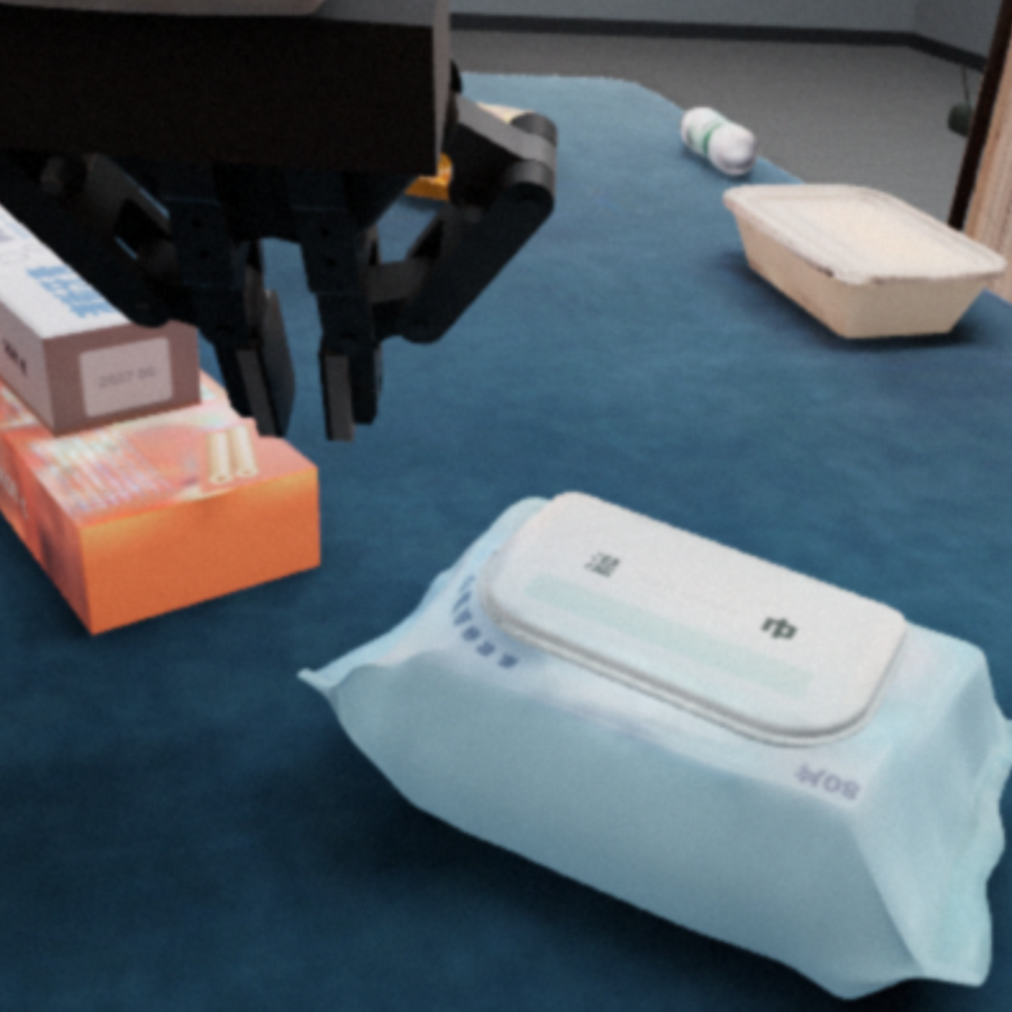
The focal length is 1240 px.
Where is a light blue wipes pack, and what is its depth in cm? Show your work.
Location: (605, 677)
Endpoints: (418, 605), (997, 860)
Size in pixels = √((997 − 418)² + (860 − 605)²) = 633 px
Physical size ≈ 17.5 cm
Distance from the camera = focal length × physical size / size in pixels = 1240 × 17.5 / 633 = 34.3 cm
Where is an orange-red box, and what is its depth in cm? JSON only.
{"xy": [129, 482], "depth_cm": 43.9}
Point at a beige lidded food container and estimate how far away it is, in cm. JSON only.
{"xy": [841, 311], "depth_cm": 74.0}
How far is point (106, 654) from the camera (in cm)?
42.2
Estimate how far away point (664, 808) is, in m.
0.310
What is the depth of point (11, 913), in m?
0.324
